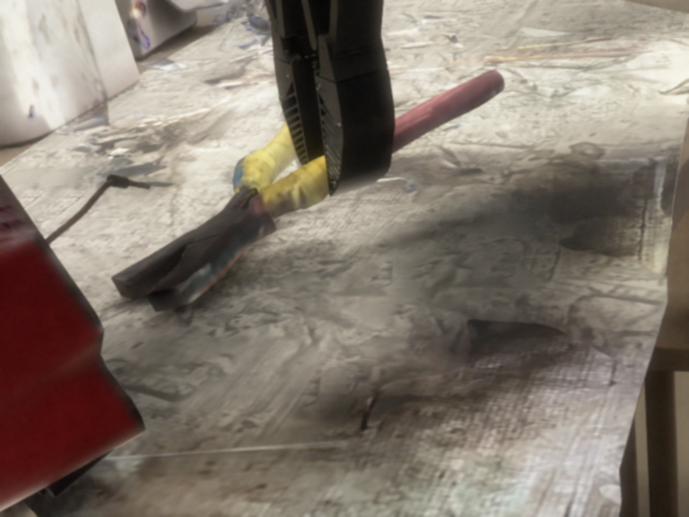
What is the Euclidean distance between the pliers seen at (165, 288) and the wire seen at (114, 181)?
~2.7 inches.
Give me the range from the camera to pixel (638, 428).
~68.8 inches.
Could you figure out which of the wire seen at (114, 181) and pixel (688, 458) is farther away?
Pixel (688, 458).
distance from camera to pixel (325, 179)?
~23.2 inches.
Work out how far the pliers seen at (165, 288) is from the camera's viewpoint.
~22.1 inches.
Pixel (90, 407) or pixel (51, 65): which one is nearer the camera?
Pixel (90, 407).
